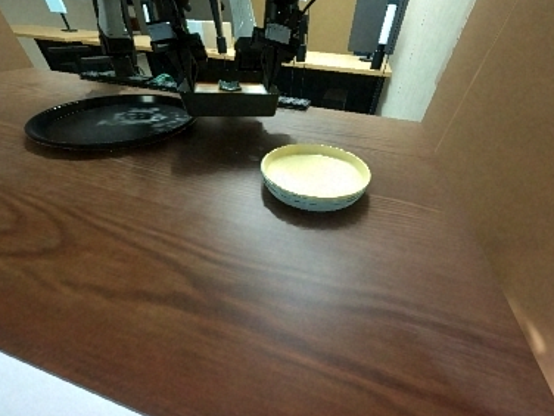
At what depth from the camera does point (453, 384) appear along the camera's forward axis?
0.180 metres

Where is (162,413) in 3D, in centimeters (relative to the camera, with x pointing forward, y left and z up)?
(16.8, 8.5, -15.5)

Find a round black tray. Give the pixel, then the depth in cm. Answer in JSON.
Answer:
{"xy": [153, 124], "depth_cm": 58.8}

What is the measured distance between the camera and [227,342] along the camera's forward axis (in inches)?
8.06

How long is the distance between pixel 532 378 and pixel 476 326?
4.9cm

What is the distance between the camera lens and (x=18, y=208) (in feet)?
1.116

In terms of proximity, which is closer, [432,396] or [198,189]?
[432,396]

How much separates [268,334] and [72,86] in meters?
1.103

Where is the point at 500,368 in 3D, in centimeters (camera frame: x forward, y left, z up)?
(18.9, -20.2, -14.5)

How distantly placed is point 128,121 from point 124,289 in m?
0.515

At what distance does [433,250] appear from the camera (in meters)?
0.293

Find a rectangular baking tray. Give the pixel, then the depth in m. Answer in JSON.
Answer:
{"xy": [257, 99], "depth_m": 0.424}

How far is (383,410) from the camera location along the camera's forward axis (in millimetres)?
168

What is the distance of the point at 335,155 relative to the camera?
45.0 centimetres

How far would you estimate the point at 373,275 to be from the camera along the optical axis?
10.31 inches

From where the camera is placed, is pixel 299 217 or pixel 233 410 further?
pixel 299 217

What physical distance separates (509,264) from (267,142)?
1.532 feet

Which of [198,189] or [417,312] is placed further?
[198,189]

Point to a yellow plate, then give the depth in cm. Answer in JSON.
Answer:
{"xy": [332, 167], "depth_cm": 42.3}

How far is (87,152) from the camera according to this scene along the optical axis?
47.4 cm
